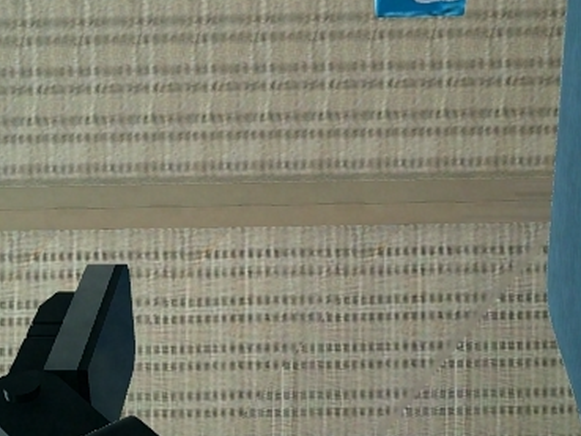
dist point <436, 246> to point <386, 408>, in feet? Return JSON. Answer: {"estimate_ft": 0.7}
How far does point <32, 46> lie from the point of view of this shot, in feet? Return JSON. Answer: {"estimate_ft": 4.9}
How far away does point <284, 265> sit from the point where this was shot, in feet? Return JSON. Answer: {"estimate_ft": 4.9}
